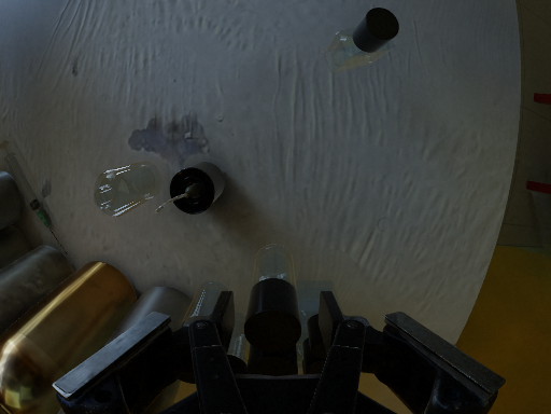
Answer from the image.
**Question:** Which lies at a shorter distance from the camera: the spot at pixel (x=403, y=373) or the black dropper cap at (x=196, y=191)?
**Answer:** spot at pixel (x=403, y=373)

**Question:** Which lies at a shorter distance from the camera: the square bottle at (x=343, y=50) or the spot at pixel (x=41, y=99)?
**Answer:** square bottle at (x=343, y=50)

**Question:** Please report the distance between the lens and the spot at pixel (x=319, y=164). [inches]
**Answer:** 8.4

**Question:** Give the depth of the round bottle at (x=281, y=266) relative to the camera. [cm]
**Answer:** 19.0

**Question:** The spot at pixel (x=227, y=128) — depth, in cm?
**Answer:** 20.6

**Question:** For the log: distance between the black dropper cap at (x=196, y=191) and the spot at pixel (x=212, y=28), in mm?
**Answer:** 130

